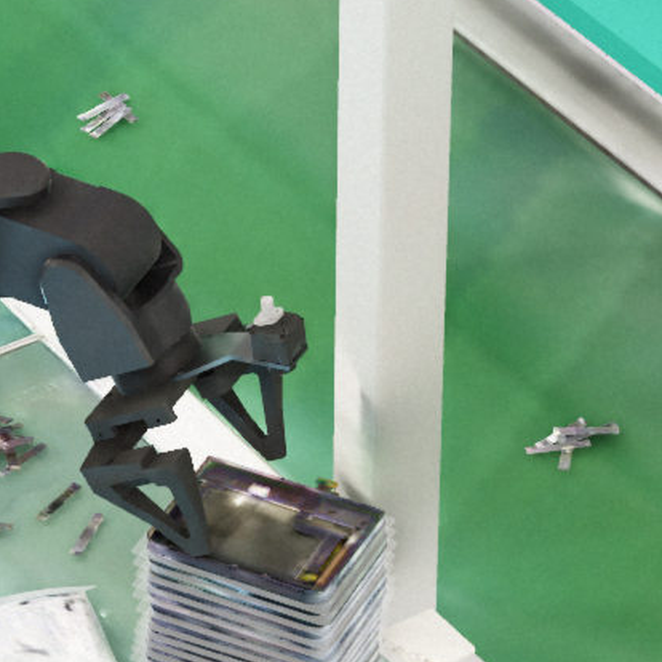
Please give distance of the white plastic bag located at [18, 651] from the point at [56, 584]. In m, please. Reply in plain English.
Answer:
My estimate is 0.08 meters.
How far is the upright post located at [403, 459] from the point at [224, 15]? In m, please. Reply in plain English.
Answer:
Best guess: 0.72 meters.
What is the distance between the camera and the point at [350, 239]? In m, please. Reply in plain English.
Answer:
3.00 meters.
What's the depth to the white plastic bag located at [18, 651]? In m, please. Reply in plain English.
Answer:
I'd say 3.12 meters.
